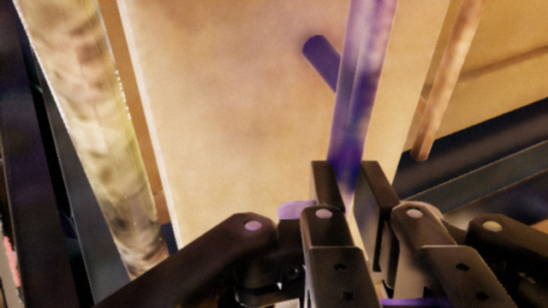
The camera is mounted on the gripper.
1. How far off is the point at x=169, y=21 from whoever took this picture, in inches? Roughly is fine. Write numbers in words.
five inches
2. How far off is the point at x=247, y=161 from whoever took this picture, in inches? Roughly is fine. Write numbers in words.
seven inches
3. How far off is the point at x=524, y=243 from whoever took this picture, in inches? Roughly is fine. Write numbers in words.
four inches
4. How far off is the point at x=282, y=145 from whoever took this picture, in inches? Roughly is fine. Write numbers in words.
seven inches
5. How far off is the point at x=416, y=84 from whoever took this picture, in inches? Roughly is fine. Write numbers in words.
eight inches
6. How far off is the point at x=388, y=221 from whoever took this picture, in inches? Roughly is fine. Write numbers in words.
five inches
